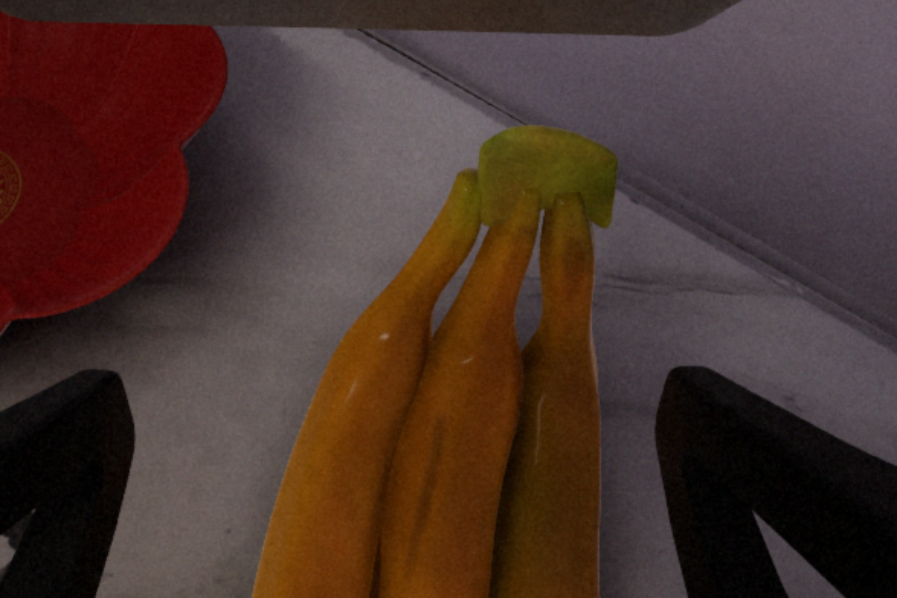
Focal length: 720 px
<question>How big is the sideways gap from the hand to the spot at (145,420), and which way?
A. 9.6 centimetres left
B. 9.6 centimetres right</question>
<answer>A</answer>
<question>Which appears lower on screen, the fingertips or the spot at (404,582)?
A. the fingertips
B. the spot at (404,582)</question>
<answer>B</answer>
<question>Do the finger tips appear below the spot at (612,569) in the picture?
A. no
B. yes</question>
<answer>A</answer>
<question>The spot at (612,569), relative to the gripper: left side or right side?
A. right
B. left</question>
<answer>A</answer>
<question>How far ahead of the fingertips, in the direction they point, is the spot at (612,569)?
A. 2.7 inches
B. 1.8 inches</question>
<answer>A</answer>
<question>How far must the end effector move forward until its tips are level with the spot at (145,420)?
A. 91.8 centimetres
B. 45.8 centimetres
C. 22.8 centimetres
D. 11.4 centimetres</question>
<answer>D</answer>
